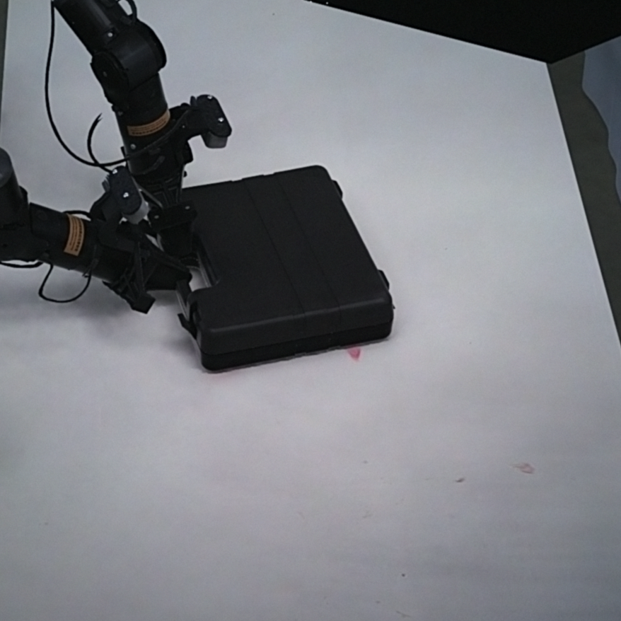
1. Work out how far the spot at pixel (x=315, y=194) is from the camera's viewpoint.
2.59 m
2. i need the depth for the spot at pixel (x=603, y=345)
2.47 m
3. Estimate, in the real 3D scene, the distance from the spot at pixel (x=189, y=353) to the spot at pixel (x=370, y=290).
0.21 m
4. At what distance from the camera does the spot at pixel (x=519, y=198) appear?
2.68 m
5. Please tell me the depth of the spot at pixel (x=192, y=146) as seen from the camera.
2.76 m
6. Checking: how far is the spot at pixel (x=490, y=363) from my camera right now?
2.45 m
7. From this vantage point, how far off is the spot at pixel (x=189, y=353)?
2.46 m
